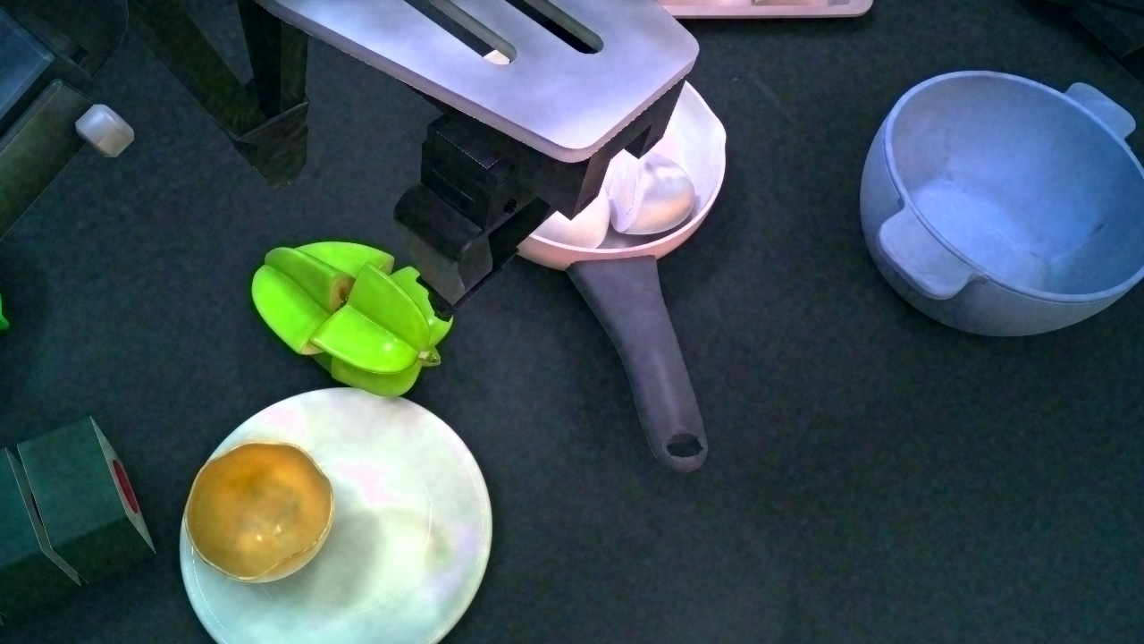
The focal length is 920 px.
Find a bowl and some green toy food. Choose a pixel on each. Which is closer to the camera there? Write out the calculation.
Bowl: pixel (979, 241), depth ≈ 42.4 cm
Green toy food: pixel (387, 341), depth ≈ 30.9 cm
Comparison: 30.9 < 42.4
Closer: green toy food
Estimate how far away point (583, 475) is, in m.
0.34
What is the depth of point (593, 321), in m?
0.37
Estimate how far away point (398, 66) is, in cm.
15.8
